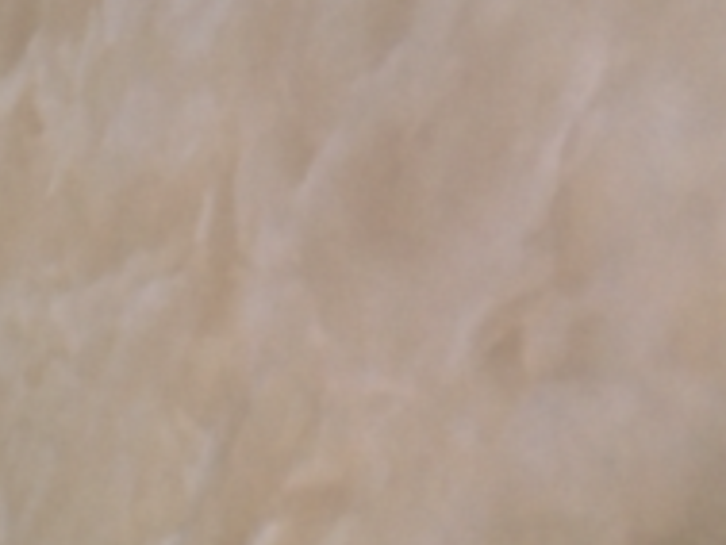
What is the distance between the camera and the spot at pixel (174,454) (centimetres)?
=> 28.2cm
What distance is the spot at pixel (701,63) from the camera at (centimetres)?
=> 18.9cm
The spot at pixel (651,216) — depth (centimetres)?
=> 19.1cm
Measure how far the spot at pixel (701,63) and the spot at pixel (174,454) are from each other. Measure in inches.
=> 6.5in
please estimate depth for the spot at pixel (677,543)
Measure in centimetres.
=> 17.7cm
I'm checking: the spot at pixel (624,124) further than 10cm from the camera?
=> yes
